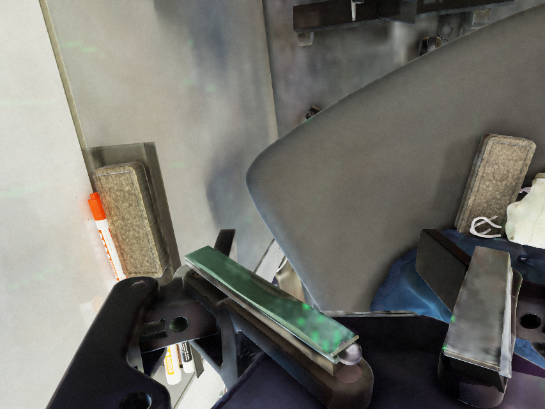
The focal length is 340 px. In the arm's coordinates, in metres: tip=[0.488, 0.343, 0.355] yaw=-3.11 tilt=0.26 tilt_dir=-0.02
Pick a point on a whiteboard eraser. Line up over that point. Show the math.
Whiteboard eraser: at (134, 254)
Where the gripper would land: (345, 147)
Offset right in the image ≈ -0.215 m
Offset up in the image ≈ -0.100 m
Image right, in the arm's axes = (cos(yaw), sin(yaw)) = (cos(-3.11), sin(-3.11)) = (-1.000, -0.032)
Image up, in the arm's axes = (-sin(yaw), cos(yaw)) = (0.032, -1.000)
Move = offset right × image right + offset up × image up = -0.215 × (-1.000, -0.032) + (-0.100) × (0.032, -1.000) = (0.212, 0.107) m
Target = tip + move = (0.488, 0.343) + (0.212, 0.107) = (0.700, 0.450) m
Length of the move = √(0.212² + 0.107²) = 0.237 m
Already lined up (within 0.02 m)? 0.237 ≥ 0.02, so no
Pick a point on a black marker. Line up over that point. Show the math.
Black marker: at (184, 348)
Where the gripper would land: (345, 147)
Offset right in the image ≈ -0.172 m
Offset up in the image ≈ -0.229 m
Image right, in the arm's axes = (cos(yaw), sin(yaw)) = (cos(-3.11), sin(-3.11)) = (-1.000, -0.032)
Image up, in the arm's axes = (-sin(yaw), cos(yaw)) = (0.032, -1.000)
Move = offset right × image right + offset up × image up = -0.172 × (-1.000, -0.032) + (-0.229) × (0.032, -1.000) = (0.165, 0.235) m
Target = tip + move = (0.488, 0.343) + (0.165, 0.235) = (0.653, 0.578) m
Length of the move = √(0.165² + 0.235²) = 0.287 m
Already lined up (within 0.02 m)? 0.287 ≥ 0.02, so no
